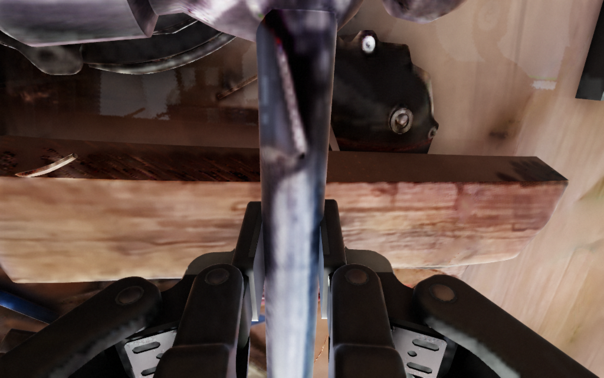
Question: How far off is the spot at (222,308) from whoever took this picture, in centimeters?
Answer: 6.7

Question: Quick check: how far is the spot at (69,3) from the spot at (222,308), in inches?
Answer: 2.8

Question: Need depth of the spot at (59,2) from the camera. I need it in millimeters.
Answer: 65

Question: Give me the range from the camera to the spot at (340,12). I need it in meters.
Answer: 0.075

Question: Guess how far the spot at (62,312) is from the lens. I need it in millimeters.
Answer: 241

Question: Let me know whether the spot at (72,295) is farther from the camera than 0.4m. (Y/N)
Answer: N

